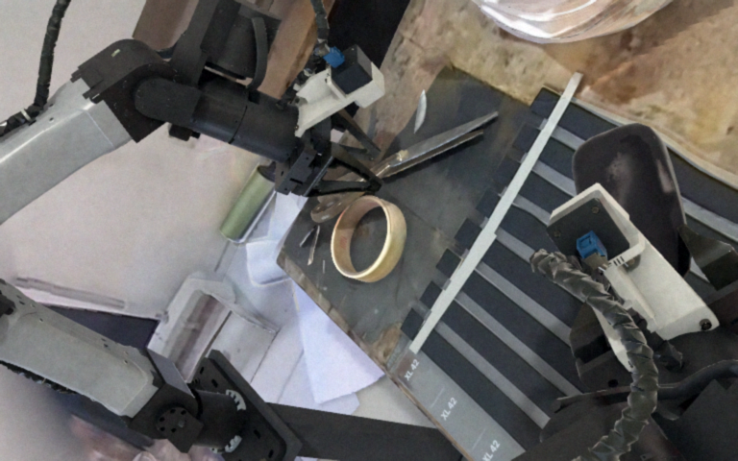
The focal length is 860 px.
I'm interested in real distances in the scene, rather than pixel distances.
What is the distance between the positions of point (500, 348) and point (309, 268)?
30.0cm

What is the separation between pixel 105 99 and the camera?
2.314ft

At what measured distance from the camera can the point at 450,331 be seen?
0.826 m

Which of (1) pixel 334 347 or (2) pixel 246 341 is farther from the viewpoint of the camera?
(2) pixel 246 341

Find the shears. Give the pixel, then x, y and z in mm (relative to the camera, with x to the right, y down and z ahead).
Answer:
[437,142], at (71, -91, 887)

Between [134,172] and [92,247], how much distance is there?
0.170 metres

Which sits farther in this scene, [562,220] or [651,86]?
[651,86]

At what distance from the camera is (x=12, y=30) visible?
4.643ft

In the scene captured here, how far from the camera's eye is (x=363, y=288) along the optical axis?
3.049ft

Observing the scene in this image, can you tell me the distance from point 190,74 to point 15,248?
0.987 metres

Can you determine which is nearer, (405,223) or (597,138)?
(597,138)

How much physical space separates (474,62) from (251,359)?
39.19 inches

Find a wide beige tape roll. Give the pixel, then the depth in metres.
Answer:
[395, 231], 0.892 metres

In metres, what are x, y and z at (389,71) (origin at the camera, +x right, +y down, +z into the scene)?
(0.024, -0.184, 0.992)

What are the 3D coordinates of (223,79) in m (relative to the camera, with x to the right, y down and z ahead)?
(-0.133, -0.138, 0.784)

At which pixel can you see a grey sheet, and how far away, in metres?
(416, 367), 0.845 metres

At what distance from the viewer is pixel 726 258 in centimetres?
44.4

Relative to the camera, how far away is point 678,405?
402 mm

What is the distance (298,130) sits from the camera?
79.3 centimetres

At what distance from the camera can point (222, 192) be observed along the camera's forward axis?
70.26 inches
